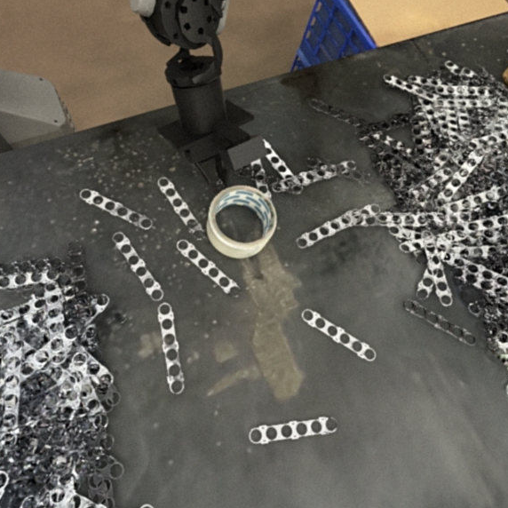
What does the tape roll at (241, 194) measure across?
Around 9.3 centimeters.
